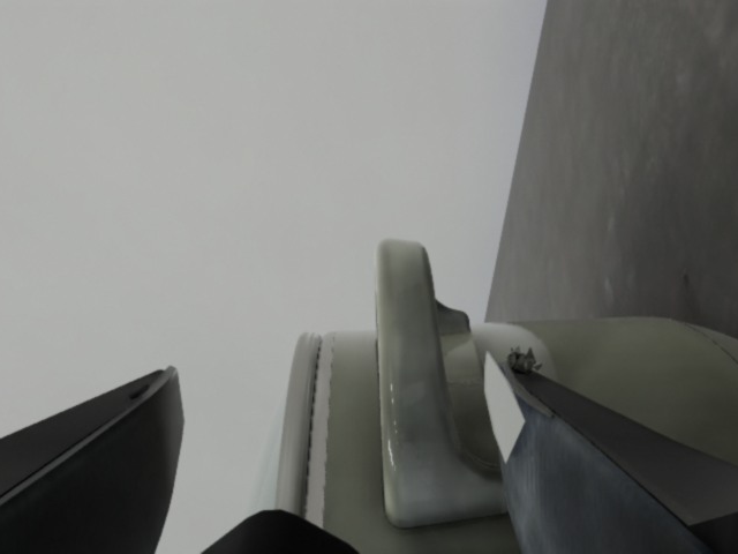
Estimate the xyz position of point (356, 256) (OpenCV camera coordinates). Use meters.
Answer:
(-0.011, -0.018, 0.671)

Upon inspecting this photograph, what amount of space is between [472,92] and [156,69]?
8.97 inches

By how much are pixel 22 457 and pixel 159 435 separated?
1.00 inches

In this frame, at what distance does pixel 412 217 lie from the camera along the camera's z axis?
2.105 ft

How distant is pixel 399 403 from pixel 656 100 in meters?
0.240

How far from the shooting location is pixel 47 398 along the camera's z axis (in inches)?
31.77

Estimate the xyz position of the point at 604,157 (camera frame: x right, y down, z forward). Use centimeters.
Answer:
(11.9, -6.0, 38.9)

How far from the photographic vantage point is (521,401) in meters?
0.096

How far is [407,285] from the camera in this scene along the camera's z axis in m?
0.147

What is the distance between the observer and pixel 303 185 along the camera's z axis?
618 mm

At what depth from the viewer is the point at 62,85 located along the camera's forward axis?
1.821 ft

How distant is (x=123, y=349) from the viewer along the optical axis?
753 millimetres

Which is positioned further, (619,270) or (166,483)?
(619,270)

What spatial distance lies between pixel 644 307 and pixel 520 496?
0.842ft

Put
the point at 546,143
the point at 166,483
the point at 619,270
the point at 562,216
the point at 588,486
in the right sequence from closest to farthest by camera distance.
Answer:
the point at 588,486 → the point at 166,483 → the point at 619,270 → the point at 562,216 → the point at 546,143

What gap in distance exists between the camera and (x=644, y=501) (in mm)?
64
